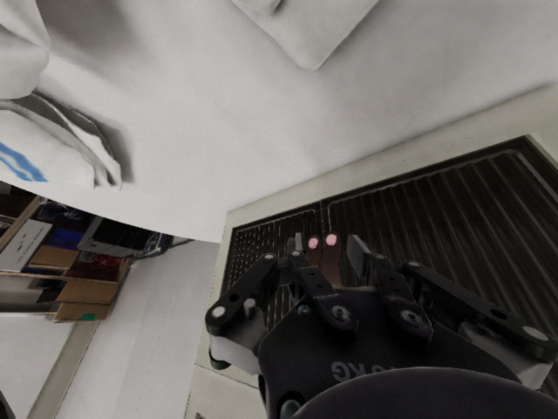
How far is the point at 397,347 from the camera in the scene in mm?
62

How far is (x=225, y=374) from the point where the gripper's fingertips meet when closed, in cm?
22.5

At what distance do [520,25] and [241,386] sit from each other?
1.374 ft

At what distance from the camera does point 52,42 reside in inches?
5.88

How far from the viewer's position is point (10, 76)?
10.3 centimetres

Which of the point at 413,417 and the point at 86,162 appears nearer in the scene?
the point at 413,417

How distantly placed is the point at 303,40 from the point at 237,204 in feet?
0.96

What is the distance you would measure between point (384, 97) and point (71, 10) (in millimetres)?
268

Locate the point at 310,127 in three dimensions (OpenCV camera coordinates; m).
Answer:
(0.038, -0.097, 0.208)

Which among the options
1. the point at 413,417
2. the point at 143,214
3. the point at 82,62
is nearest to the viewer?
the point at 413,417

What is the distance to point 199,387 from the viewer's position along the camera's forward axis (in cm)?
24.5

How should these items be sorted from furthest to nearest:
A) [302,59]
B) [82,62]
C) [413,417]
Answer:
[82,62], [302,59], [413,417]

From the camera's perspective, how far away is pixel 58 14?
134mm

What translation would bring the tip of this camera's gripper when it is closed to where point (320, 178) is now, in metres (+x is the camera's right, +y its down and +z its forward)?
(0.022, -0.081, 0.107)

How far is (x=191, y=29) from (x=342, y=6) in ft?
0.38

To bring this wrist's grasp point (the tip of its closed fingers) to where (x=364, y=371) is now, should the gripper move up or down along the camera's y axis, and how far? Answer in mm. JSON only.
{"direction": "down", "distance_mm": 18}

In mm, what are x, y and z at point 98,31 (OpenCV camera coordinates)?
(-147, -144, 142)

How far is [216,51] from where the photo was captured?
149 mm

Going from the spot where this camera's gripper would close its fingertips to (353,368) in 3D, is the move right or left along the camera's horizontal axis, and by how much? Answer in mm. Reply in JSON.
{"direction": "left", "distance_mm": 19}

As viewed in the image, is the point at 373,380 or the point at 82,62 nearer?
the point at 373,380

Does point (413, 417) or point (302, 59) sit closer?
point (413, 417)

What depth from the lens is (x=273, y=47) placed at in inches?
5.73

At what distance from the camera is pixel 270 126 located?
0.21m

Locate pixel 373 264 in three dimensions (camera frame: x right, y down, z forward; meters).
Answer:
(0.059, 0.035, 0.109)

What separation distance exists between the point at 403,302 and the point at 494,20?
0.21m

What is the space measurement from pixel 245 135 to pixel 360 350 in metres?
0.23

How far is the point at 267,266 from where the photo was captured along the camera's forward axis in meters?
0.11
